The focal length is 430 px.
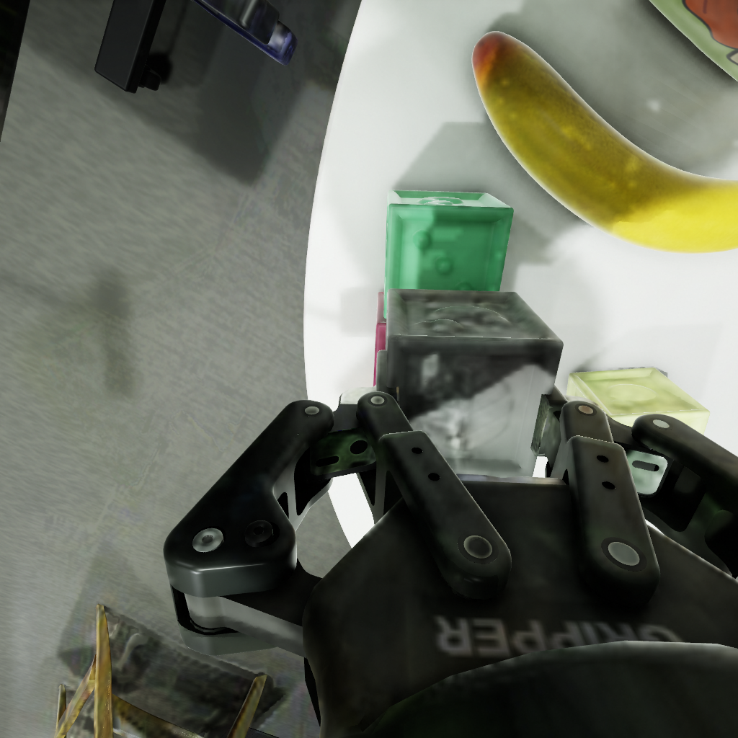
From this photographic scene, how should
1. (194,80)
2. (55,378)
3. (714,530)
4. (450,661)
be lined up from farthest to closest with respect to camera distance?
(55,378), (194,80), (714,530), (450,661)

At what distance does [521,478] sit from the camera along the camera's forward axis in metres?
0.101

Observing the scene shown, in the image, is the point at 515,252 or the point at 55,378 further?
the point at 55,378

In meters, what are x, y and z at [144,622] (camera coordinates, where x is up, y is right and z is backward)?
(-0.975, -0.864, -1.644)

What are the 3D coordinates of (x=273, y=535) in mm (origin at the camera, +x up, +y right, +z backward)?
(-33, -19, -83)

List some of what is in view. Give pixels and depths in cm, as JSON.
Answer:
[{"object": "yellow banana", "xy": [703, 207], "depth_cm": 19.7}]

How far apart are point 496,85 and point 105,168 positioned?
1011mm

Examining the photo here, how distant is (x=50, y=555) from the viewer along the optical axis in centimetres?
149.1

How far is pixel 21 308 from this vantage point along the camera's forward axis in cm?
107.6

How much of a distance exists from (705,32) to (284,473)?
24.7 cm

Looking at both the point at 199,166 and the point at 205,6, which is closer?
the point at 205,6

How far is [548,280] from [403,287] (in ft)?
0.333

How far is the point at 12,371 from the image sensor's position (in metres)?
1.161

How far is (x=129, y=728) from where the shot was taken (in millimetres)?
1406

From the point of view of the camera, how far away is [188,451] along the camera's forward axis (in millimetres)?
1262

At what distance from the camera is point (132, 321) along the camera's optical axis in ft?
3.545

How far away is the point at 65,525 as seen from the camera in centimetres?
142.2

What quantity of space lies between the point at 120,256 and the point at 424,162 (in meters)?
1.007
